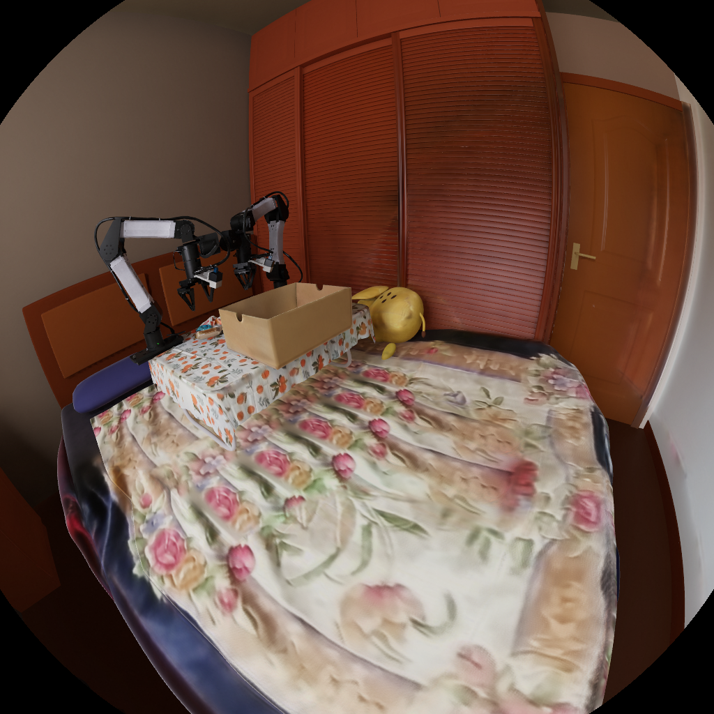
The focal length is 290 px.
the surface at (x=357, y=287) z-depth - 163.7 cm
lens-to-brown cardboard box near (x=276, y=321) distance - 65.1 cm
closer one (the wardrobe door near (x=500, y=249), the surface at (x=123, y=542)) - The surface at (x=123, y=542)
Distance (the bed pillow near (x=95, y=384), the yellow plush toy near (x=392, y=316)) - 138.1 cm
